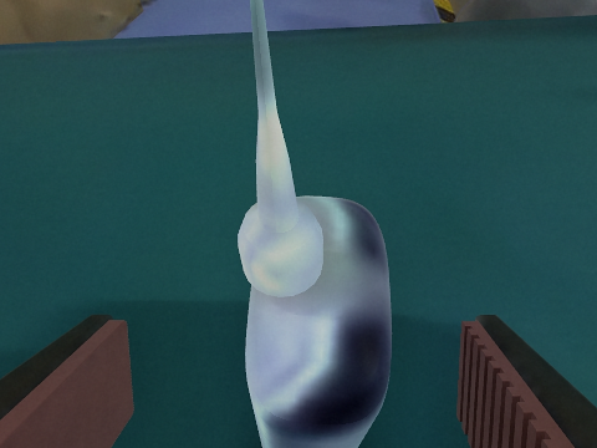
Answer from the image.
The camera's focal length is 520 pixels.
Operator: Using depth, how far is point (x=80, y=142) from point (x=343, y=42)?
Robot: I'd say 4.8 inches.
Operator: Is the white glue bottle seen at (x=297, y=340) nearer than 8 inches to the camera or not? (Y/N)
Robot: Y.
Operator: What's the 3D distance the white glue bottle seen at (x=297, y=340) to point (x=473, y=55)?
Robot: Estimated: 7.3 inches.
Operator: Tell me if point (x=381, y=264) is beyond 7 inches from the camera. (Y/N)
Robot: N.
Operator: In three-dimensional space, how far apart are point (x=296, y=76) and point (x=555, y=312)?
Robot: About 5.5 inches, straight-line.
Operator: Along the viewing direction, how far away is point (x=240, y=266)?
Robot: I'd estimate 6.9 inches.
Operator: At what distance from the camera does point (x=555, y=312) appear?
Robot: Around 6.3 inches.
